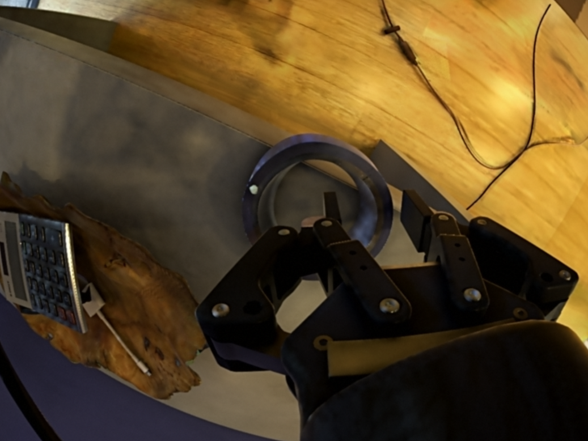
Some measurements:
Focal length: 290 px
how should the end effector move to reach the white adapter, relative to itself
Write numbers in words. left twenty-eight centimetres, down twelve centimetres and forward one centimetre
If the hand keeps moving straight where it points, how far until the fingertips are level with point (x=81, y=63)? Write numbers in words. three centimetres
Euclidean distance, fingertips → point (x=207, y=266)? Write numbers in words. fourteen centimetres
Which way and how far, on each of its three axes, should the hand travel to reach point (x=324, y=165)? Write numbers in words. left two centimetres, up one centimetre and forward five centimetres
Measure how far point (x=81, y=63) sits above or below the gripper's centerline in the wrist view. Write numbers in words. up eleven centimetres
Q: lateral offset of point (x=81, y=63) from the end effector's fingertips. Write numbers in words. left twenty-two centimetres
